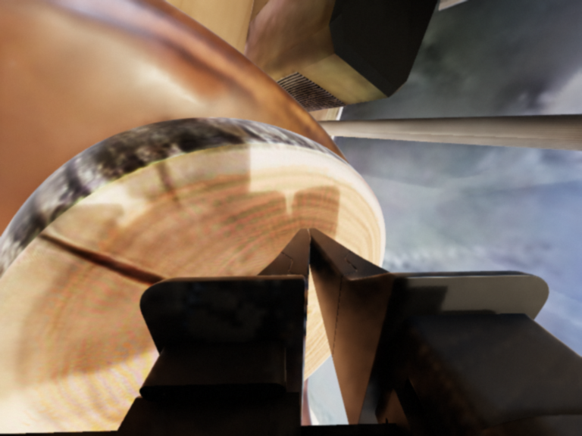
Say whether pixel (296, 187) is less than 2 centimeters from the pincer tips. No.
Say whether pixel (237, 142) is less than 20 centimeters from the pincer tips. Yes.
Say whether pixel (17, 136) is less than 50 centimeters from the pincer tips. Yes.
